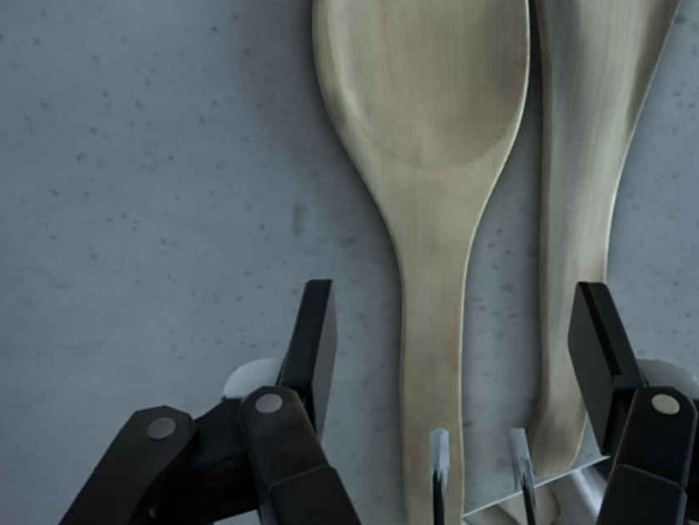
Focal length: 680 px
the light wooden utensil @ (387,100) left/right of gripper - Left
the light wooden utensil @ (387,100) camera range - 201 mm
pixel (263,245) side-to-side offset from the jaws - 61 mm left
pixel (263,245) distance along gripper axis - 48 mm
pixel (135,314) lateral offset from jaws - 107 mm left
